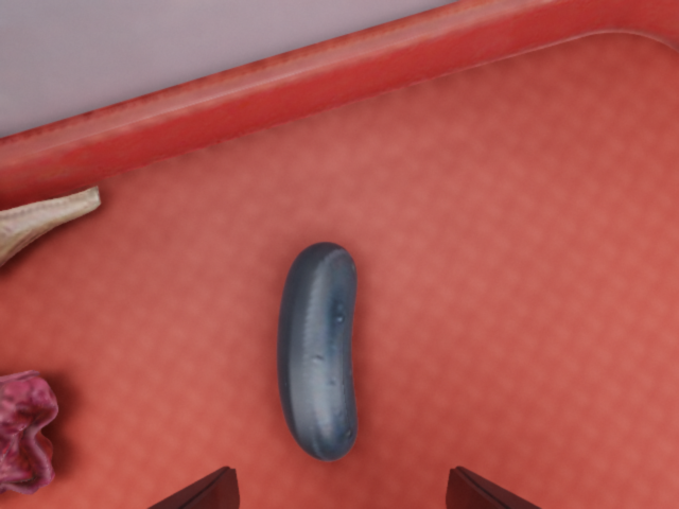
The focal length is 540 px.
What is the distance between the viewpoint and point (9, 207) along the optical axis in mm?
187

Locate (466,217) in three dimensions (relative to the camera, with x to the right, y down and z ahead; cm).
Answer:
(4.4, -1.3, 18.7)

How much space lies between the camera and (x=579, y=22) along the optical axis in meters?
0.184

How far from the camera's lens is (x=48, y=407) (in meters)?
0.169

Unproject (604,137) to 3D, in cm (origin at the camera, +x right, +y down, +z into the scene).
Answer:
(9.2, -4.1, 18.8)

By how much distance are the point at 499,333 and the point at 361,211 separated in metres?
0.064

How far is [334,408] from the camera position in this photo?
0.534 ft

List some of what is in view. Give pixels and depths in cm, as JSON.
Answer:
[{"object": "tan seashell", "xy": [53, 211], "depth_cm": 17.7}]

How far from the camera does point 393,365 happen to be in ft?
0.610

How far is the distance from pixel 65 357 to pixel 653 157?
0.708ft

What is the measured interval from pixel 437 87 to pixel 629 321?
10.5 centimetres

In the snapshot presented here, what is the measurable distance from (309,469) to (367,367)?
0.040 meters

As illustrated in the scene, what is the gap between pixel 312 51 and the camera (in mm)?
174

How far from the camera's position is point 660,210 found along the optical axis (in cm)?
18.7

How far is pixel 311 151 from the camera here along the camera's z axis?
7.41 inches
